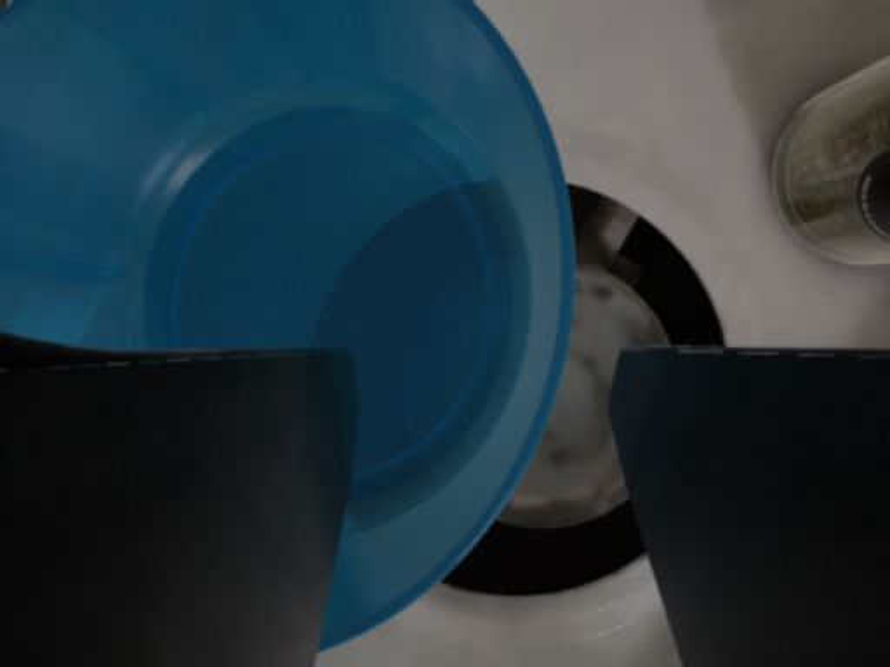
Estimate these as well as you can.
Input: How far apart sideways are the gripper tips and the surface at (882, 160), and in what direction (centimeters)?
Output: 7.2 cm right
Input: Tell me whether the jaws would still fall short of the surface at (882, 160) once pushed 10 cm along their axis. Reply YES or NO.
Output: NO
Input: Work out how far left or right the surface at (642, 75) is from the claw. Give it in centimeters.
Output: 4.1 cm right
Input: Give the along-axis distance from the fingertip plane to the surface at (642, 75). Give it in centimeters.
Output: 9.5 cm
